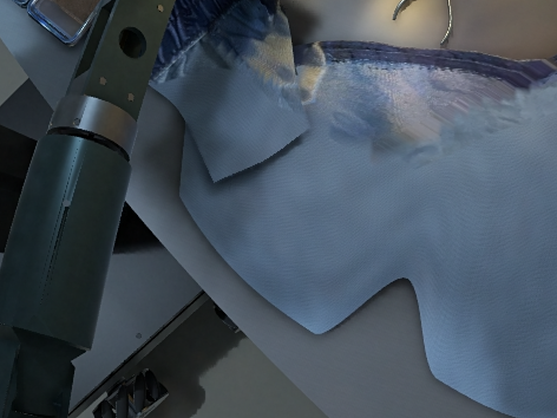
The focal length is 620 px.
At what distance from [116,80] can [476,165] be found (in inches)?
13.94

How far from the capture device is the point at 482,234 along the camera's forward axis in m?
0.542

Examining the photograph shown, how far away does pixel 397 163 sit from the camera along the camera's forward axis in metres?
0.567

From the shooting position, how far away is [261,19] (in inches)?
21.71

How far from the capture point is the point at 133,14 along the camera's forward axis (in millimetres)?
332

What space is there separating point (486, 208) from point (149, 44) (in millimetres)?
345

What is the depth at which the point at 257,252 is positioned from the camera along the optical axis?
0.581m

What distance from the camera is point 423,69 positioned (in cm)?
57.1

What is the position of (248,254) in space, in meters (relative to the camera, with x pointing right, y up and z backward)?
(-0.028, -0.043, -0.585)

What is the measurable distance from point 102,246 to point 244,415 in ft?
3.627

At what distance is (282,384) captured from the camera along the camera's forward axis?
51.44 inches

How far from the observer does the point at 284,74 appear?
1.850 ft

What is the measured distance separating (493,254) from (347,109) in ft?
0.626

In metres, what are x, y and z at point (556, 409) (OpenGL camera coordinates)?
(0.255, -0.196, -0.530)

